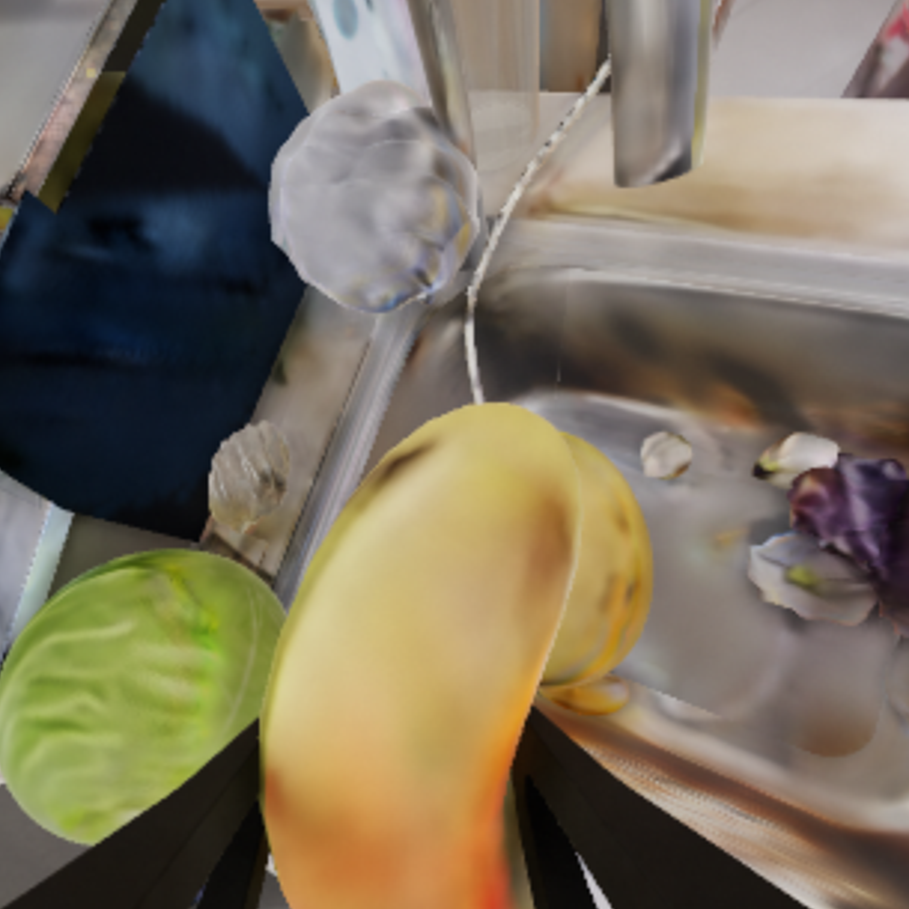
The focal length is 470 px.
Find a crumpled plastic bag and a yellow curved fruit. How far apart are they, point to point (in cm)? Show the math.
Crumpled plastic bag: at (371, 201), depth ≈ 24.6 cm
Yellow curved fruit: at (403, 597), depth ≈ 6.9 cm
Difference in the image plane ≈ 17.3 cm
Depth difference = 24.6 - 6.9 = 17.7 cm
Total distance = √(difference in the image plane² + depth difference²) = √(17.3² + 17.7²) = 24.8 cm
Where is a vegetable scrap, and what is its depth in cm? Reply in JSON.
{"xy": [797, 454], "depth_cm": 38.5}
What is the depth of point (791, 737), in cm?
38.4
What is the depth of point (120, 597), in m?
0.208
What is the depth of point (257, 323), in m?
0.333
